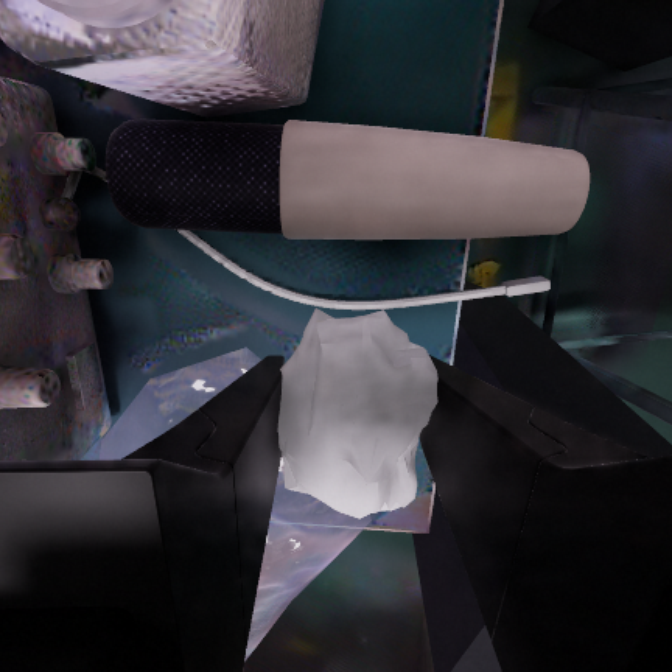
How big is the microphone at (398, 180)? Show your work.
Actual span ≈ 13.7 cm
Edge pixels: (105, 177), (589, 182)
Apparent span = √((589 − 105)² + (182 − 177)²) = 484 px
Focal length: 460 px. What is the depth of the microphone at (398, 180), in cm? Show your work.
Distance = focal length × actual span / apparent span = 460 × 13.7 / 484 = 13.0 cm
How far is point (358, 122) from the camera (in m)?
0.154
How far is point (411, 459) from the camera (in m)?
0.100
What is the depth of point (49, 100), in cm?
14.7
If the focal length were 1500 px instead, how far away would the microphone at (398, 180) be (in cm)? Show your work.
Distance = focal length × actual span / apparent span = 1500 × 13.7 / 484 = 42.5 cm
